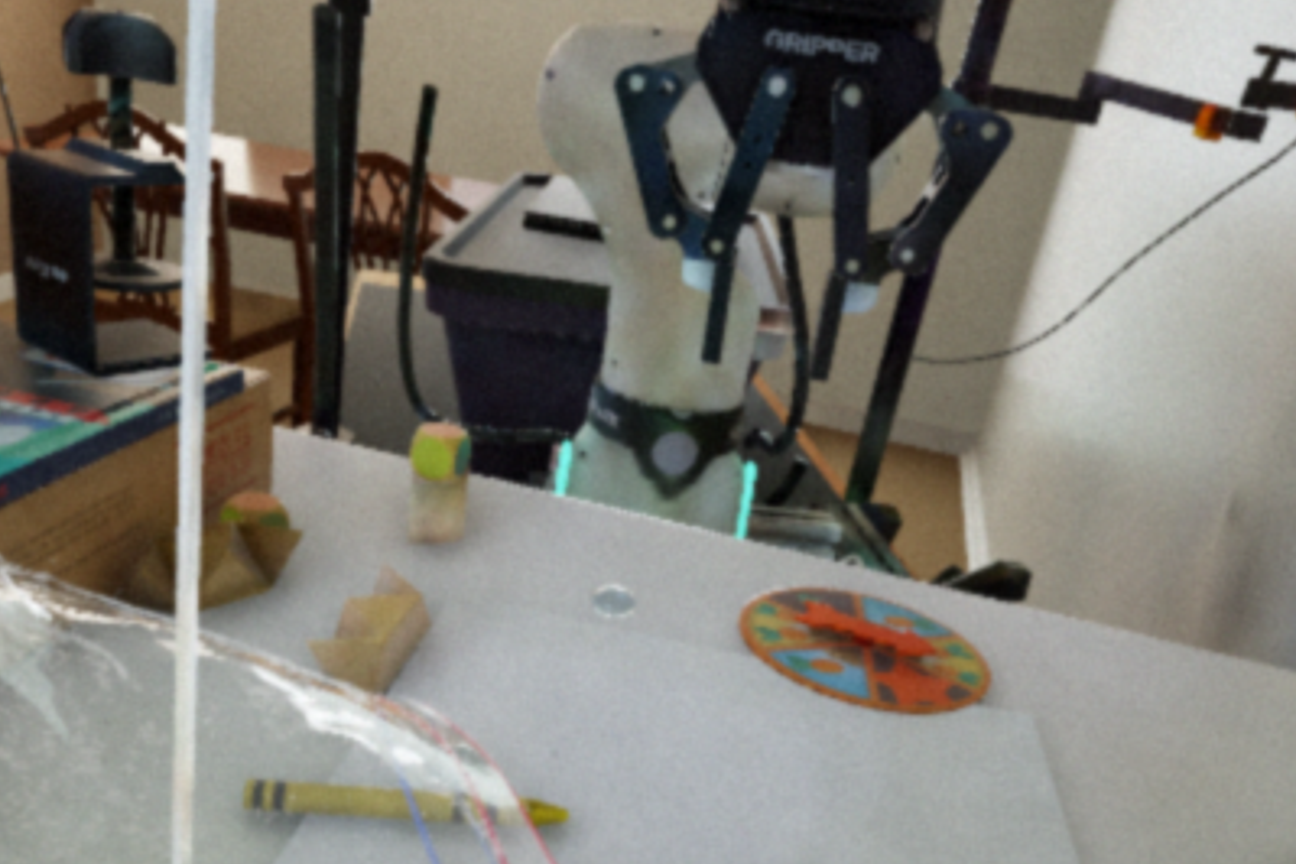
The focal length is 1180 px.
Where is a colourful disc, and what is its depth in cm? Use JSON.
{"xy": [872, 667], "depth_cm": 43.8}
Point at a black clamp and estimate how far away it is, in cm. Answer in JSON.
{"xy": [47, 297], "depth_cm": 41.5}
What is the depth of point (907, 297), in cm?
113.0
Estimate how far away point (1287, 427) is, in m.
1.386
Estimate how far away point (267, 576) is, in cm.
42.5
